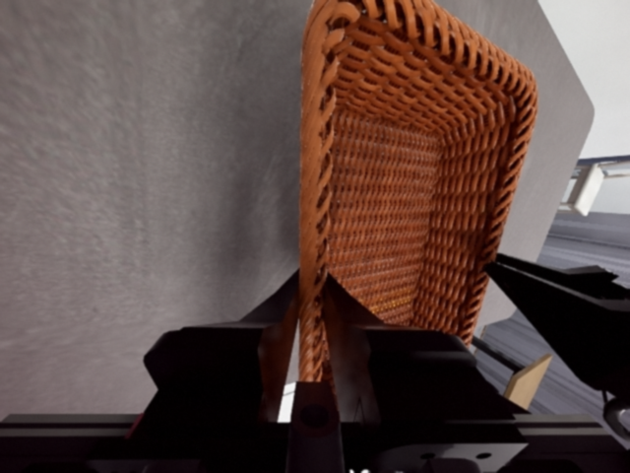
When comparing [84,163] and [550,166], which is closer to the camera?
[84,163]

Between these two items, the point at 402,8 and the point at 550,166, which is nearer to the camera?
the point at 402,8

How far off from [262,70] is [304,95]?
18.6 cm

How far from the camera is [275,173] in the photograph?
23.2 centimetres

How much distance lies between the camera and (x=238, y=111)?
0.201 m

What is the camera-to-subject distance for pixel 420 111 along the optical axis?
5.97 inches

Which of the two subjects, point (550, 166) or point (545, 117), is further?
point (550, 166)

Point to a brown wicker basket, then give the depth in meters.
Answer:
(478, 179), 0.174 meters

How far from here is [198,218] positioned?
0.208 m

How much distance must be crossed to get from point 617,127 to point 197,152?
143.9cm

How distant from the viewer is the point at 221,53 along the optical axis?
183 millimetres

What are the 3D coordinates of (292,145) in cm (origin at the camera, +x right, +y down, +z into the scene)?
(-2.8, -11.6, 23.3)

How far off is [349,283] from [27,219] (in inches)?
11.32

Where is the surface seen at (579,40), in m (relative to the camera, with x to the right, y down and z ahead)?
(0.633, -0.468, 0.440)

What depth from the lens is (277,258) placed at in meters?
0.260

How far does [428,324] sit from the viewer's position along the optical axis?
22.7 cm

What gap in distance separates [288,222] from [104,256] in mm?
192

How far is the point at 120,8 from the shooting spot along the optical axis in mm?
150
